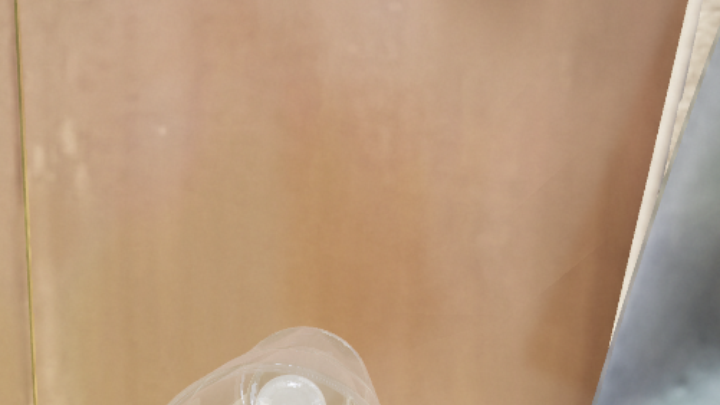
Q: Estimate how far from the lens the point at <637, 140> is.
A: 8.2 inches.
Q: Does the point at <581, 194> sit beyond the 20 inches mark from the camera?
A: No.
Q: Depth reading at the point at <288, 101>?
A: 8.3 inches.
